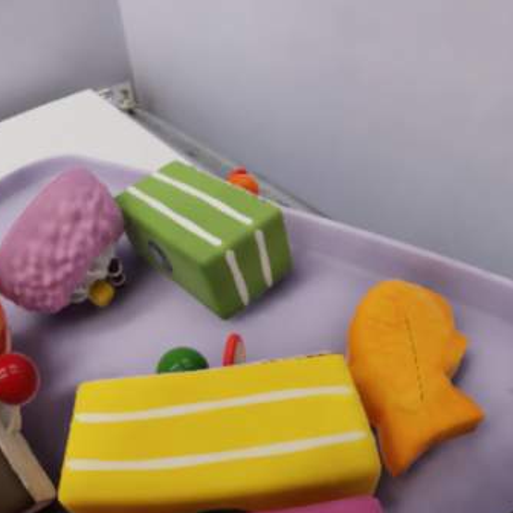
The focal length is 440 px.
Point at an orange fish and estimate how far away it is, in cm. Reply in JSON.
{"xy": [399, 348], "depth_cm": 11.2}
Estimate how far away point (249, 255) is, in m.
0.14
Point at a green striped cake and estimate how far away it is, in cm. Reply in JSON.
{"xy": [240, 249], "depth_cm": 13.5}
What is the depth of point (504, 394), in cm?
11.0
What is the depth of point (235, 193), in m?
0.15
